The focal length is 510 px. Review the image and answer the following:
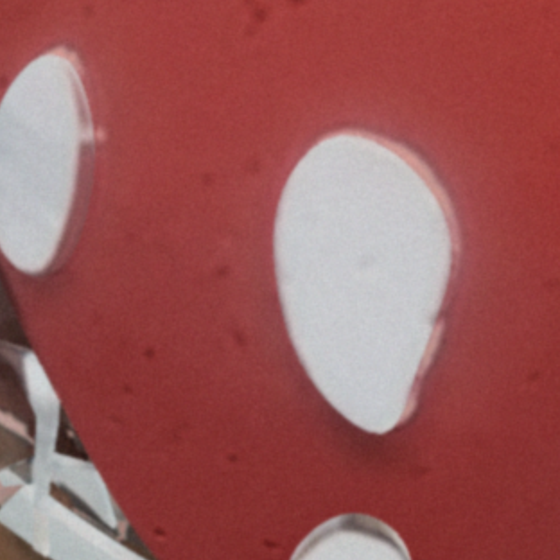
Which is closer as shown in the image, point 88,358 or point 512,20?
point 512,20

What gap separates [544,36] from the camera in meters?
0.08

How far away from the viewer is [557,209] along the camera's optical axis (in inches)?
3.39

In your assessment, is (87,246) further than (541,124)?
Yes

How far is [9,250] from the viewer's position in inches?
4.09

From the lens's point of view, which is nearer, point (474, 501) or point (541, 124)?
point (541, 124)

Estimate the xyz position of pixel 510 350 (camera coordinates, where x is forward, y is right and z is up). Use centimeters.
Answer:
(9.5, 4.7, -1.5)

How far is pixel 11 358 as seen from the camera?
0.13m

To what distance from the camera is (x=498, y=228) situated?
0.293 feet

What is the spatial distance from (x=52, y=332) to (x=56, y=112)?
0.165ft

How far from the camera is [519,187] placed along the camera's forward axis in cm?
8.6

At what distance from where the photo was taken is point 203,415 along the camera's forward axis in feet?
0.36

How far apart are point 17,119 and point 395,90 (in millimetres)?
78

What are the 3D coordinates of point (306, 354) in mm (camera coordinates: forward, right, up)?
(98, 5, -14)

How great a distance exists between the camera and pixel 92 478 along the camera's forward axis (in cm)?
13.5

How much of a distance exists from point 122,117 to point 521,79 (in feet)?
0.25

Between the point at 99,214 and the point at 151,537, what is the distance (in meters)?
0.09

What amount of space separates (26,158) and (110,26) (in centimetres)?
3.2

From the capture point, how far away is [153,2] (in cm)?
8.8

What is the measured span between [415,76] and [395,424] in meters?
0.07

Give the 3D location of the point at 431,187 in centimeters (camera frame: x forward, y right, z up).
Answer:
(9.0, 2.8, 1.7)
